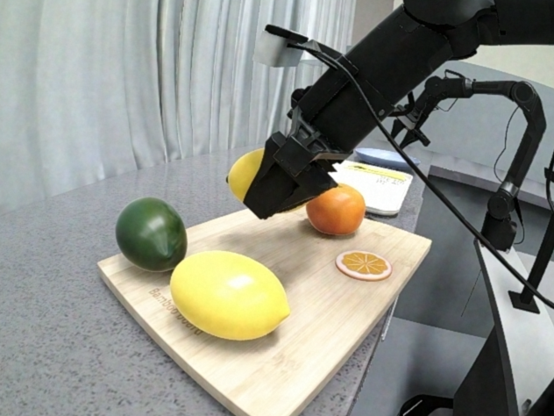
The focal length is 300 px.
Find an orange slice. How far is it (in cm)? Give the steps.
Location: (354, 261)
Endpoints: (334, 260), (392, 270)
Apparent size = √((392 - 334)² + (270 - 260)²) = 59 px
True size ≈ 5.8 cm
Depth = focal length × true size / apparent size = 300 × 5.8 / 59 = 29.5 cm
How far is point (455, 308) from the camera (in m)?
1.371
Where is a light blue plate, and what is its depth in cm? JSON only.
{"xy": [370, 153], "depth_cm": 103.8}
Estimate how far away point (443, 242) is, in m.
1.273
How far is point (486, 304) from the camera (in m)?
1.307
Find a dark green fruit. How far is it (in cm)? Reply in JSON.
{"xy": [160, 240], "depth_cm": 21.2}
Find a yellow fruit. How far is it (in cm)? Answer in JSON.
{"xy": [207, 297], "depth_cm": 15.9}
